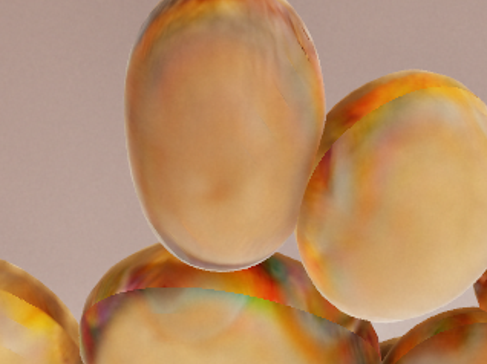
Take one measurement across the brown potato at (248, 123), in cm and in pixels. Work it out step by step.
Actual size: about 3.6 cm
Endpoints: (124, 123), (324, 123)
Apparent size = 324 - 124 = 200 px
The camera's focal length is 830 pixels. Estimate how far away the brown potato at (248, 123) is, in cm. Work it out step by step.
Distance = focal length * actual size / apparent size = 830 * 3.6 / 200 = 14.9 cm
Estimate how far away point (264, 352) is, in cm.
18.2
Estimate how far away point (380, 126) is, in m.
0.14
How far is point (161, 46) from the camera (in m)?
0.14
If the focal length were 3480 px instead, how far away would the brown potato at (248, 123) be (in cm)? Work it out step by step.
Distance = focal length * actual size / apparent size = 3480 * 3.6 / 200 = 62.6 cm
